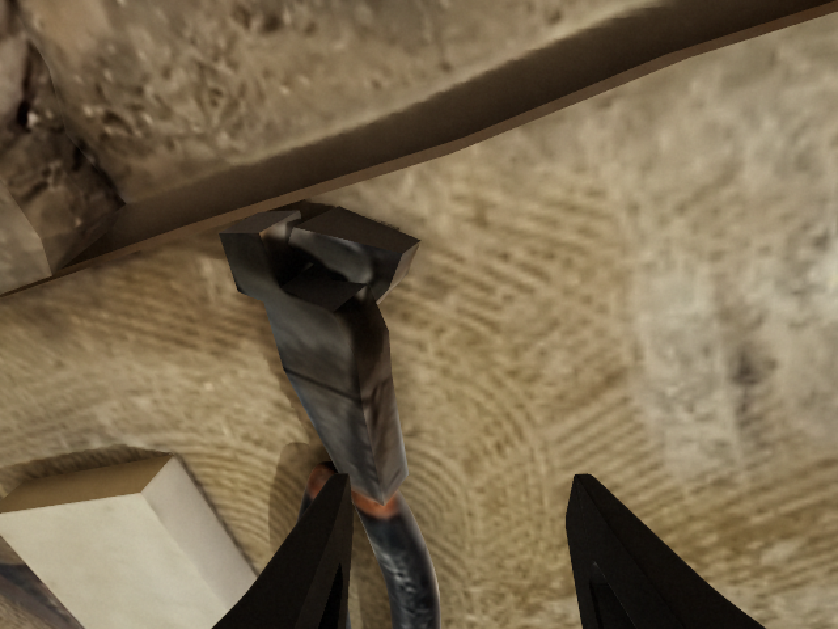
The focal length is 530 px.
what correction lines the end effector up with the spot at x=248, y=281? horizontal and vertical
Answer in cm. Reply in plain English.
You'd go 5.6 cm to the left and 1.4 cm up.
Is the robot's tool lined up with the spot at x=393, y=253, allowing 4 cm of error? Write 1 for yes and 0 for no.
1
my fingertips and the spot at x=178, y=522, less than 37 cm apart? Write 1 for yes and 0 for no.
1
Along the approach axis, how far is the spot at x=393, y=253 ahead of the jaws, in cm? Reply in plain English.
5.8 cm.
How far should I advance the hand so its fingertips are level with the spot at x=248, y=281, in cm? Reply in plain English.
It's 6.3 cm.
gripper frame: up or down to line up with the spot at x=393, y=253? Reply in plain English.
For pointing at the spot at x=393, y=253, the required vertical shift in the gripper's own frame is up.
